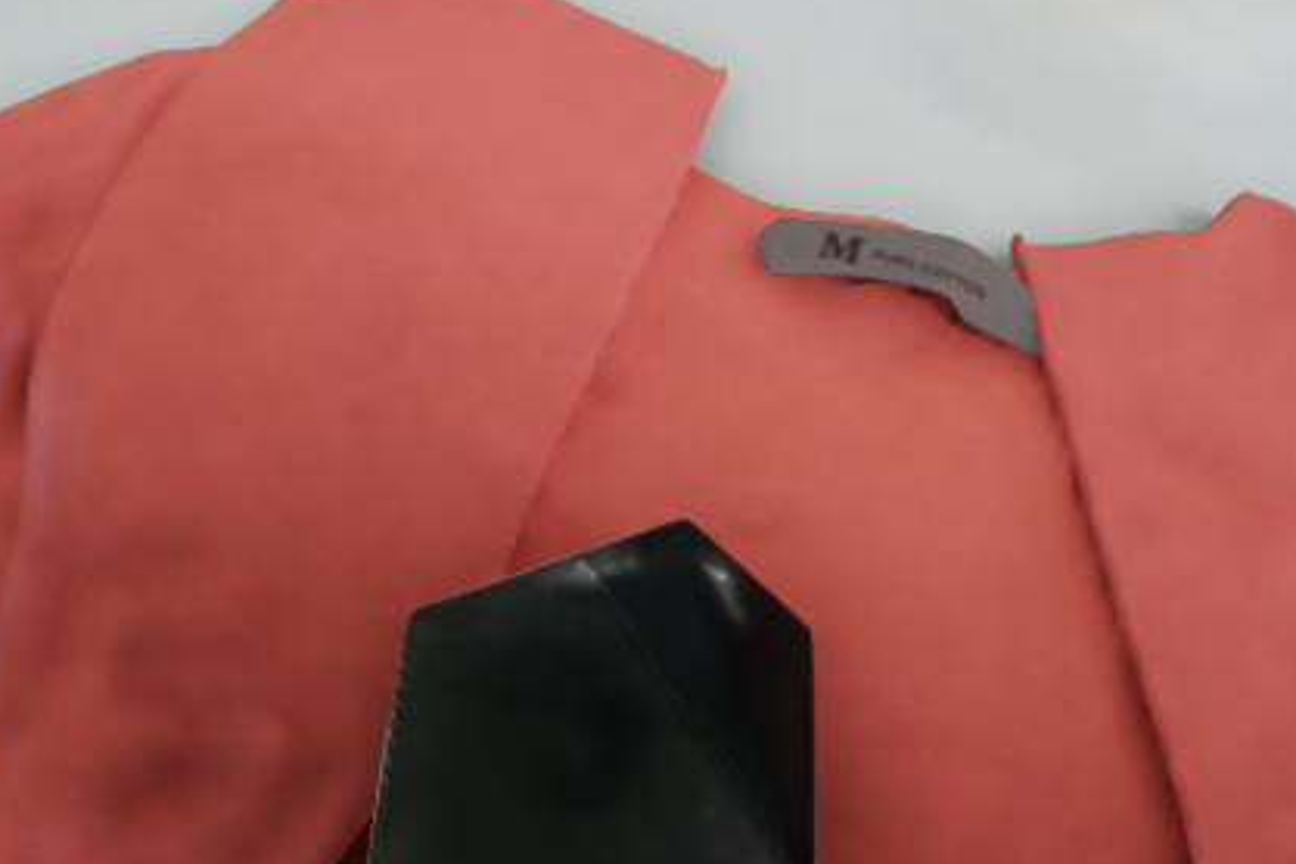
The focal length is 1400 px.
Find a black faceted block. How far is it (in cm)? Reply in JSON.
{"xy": [629, 713], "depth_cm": 17.7}
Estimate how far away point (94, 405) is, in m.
0.242
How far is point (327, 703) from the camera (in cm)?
22.2
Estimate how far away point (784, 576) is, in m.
0.243
